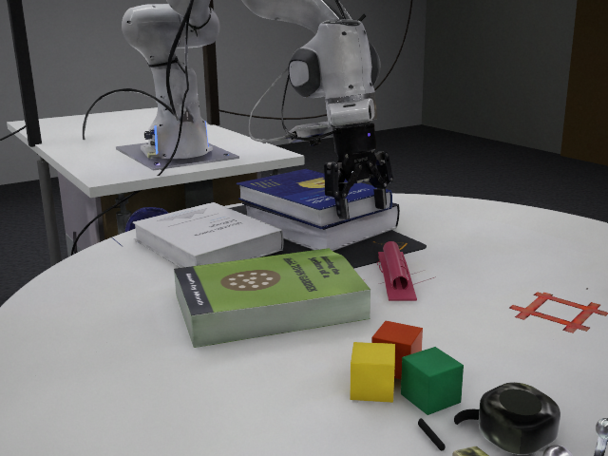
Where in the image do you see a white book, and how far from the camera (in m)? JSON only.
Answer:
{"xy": [190, 240], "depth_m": 1.182}

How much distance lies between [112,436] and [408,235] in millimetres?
747

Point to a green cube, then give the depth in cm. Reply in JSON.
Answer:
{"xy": [441, 385], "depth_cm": 74.5}

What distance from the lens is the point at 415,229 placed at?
4.410 feet

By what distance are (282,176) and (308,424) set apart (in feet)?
2.481

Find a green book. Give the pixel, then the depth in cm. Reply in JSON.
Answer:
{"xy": [218, 293], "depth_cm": 95.1}

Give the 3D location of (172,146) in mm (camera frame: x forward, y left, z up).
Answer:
(1776, 346, 214)

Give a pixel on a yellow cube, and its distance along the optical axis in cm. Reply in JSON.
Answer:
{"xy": [375, 376], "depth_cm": 76.5}

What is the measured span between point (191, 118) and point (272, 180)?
0.496 metres

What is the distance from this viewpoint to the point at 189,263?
1.144 metres

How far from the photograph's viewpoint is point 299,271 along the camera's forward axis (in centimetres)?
101.3

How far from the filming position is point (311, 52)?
1.184 meters

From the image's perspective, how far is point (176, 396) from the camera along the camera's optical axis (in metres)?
0.793

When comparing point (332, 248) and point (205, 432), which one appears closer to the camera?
point (205, 432)

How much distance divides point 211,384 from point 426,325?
320 mm

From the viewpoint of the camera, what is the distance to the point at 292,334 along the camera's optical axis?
933mm

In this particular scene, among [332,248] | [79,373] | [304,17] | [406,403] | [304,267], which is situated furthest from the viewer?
[304,17]

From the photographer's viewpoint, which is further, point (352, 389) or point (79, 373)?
point (79, 373)

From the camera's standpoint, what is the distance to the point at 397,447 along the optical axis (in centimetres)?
69.7

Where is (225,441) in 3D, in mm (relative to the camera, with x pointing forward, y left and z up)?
(712, 83, -225)

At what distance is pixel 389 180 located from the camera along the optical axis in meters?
1.247
